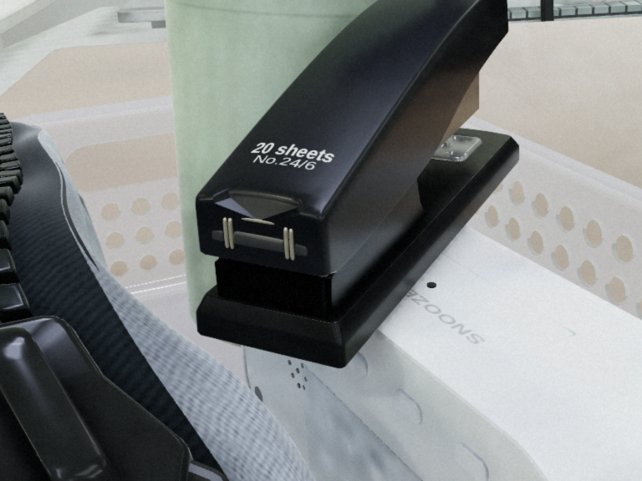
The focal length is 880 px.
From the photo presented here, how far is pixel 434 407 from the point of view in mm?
166

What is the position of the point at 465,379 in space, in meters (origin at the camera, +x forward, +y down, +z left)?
(0.161, 0.025, -0.026)

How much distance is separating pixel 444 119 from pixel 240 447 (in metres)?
0.094

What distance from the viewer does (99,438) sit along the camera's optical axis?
0.128m

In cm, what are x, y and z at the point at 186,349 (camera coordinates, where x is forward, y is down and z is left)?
(15.0, 1.9, 2.3)

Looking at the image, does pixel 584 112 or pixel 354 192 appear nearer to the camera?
pixel 354 192

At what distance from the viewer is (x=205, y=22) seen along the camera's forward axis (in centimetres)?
25.6

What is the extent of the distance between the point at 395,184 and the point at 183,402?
0.065 m

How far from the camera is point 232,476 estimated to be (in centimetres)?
14.0

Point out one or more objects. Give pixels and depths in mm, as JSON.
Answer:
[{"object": "black stapler", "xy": [341, 215], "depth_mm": 159}]

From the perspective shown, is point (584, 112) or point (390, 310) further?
point (584, 112)

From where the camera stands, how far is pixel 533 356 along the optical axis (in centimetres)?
16.7

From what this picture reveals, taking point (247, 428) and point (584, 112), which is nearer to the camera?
point (247, 428)

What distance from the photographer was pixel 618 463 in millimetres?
144

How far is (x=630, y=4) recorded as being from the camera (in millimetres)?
1639

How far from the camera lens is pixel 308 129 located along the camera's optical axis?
0.173 m

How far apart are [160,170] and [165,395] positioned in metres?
0.371

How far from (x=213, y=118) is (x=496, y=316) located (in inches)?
4.81
